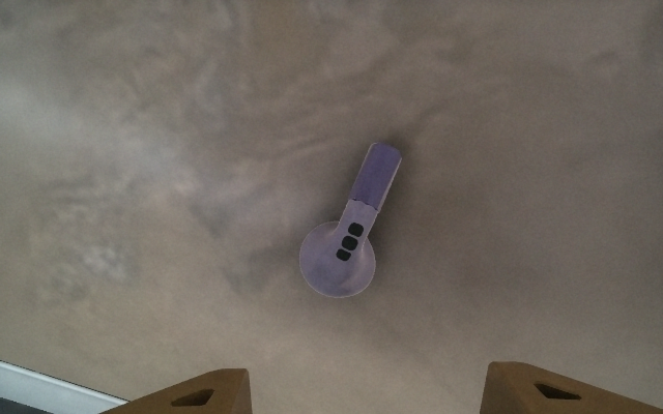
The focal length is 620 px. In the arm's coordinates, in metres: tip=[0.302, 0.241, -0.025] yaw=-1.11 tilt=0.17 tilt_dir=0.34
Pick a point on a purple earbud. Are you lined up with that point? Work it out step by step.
Purple earbud: at (343, 262)
Where the gripper would land: (356, 293)
Error right in the picture ≈ -0.003 m
Error up in the picture ≈ 0.010 m
Picture right, in the arm's axes = (cos(yaw), sin(yaw)) = (cos(-1.11), sin(-1.11)) = (0.445, -0.896)
Picture up, in the arm's axes = (-sin(yaw), cos(yaw)) = (0.896, 0.445)
Move = error right × picture right + error up × picture up = -0.003 × (0.445, -0.896) + 0.010 × (0.896, 0.445) = (0.008, 0.007) m
New position = tip + move = (0.302, 0.241) + (0.008, 0.007) = (0.310, 0.248) m
Length of the move = √(0.008² + 0.007²) = 0.011 m
Lined up (within 0.02 m)? 0.011 < 0.02, so yes
